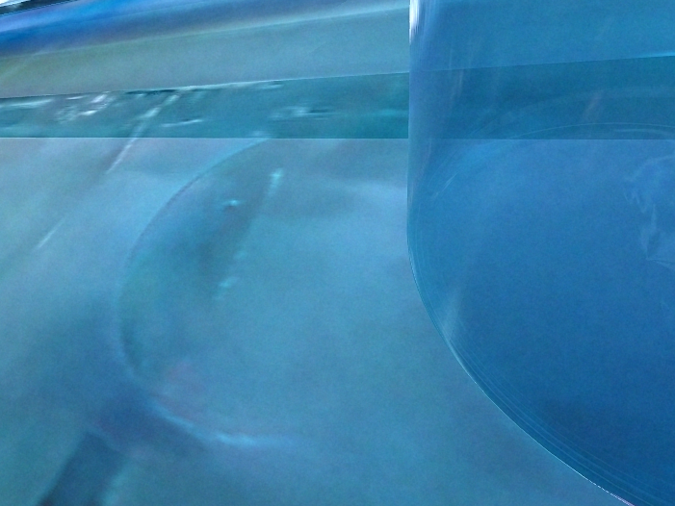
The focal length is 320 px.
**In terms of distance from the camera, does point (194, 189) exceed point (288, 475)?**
yes

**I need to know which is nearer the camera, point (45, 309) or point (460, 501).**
That would be point (460, 501).

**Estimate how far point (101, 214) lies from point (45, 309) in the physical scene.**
Roughly 63 millimetres in a straight line.

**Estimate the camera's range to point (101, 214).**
It's about 191 millimetres away.

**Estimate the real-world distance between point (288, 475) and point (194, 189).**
approx 155 millimetres

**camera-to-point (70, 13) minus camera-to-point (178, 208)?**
Point (70, 13) is farther by 362 millimetres.

